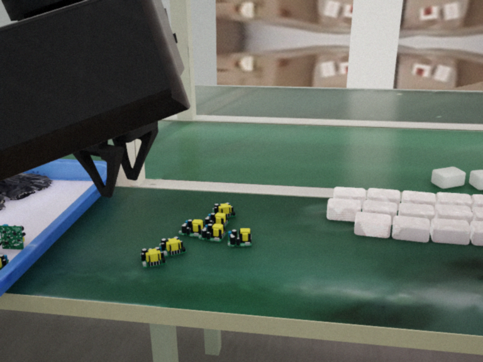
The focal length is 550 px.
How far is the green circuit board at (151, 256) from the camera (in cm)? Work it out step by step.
True size ≈ 3.2 cm
Edge pixels: (140, 259), (164, 254)
Apparent size = sqrt((164 - 140)^2 + (259 - 254)^2) = 25 px
Depth = focal length * true size / apparent size = 550 * 3.2 / 25 = 70.4 cm
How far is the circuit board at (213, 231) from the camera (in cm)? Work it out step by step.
True size ≈ 3.9 cm
Edge pixels: (201, 230), (226, 234)
Apparent size = sqrt((226 - 201)^2 + (234 - 230)^2) = 25 px
Depth = focal length * true size / apparent size = 550 * 3.9 / 25 = 85.8 cm
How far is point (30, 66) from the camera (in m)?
0.316
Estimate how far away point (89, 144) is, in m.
0.355
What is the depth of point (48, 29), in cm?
31.5
